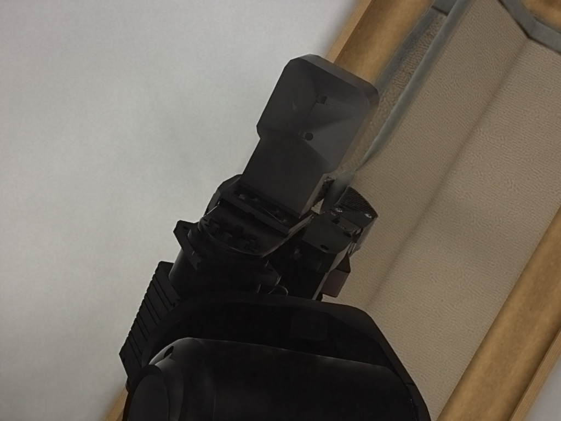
Q: Say which is more distant from the camera: point column 261, row 154 or the wooden tray near column 358, row 12.
A: the wooden tray near column 358, row 12
Q: Say which is more distant from the camera: point column 364, row 385 or point column 486, row 72.
A: point column 486, row 72
Q: What depth would a depth sensor at the camera report for point column 390, row 28? [inches]
A: 38 inches
Q: Tell me the distance between the wooden tray near column 358, row 12 and point column 548, row 72. [inches]
A: 6 inches
Q: please estimate depth for point column 548, row 72
[inches]
A: 37 inches
